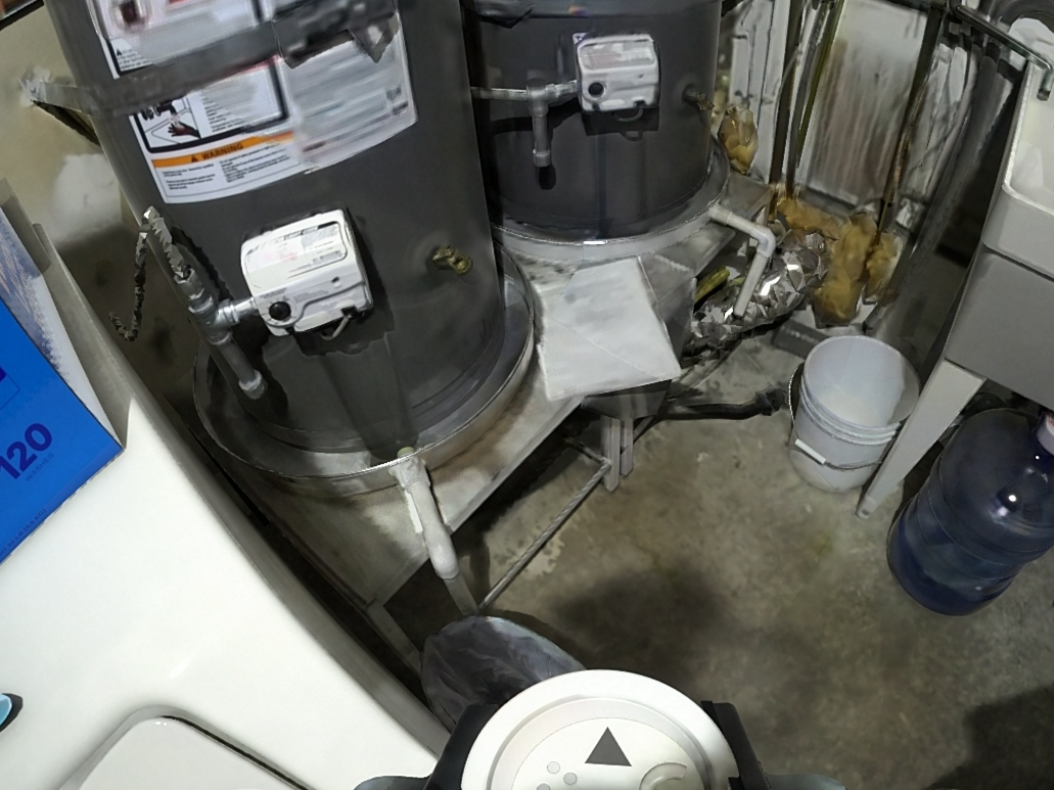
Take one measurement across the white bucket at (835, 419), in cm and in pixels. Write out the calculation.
Real size ≈ 33.2 cm
Endpoints: (801, 475), (883, 342)
Size in pixels = √((883 − 801)² + (475 − 342)²) = 156 px
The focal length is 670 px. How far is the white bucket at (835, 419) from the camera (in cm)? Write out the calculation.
Depth = focal length × real size / size in pixels = 670 × 33.2 / 156 = 142.6 cm
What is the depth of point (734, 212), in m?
1.31
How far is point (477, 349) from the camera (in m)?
0.98
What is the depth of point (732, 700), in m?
1.10
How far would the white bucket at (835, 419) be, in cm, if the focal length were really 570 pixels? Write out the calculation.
Depth = focal length × real size / size in pixels = 570 × 33.2 / 156 = 121.3 cm
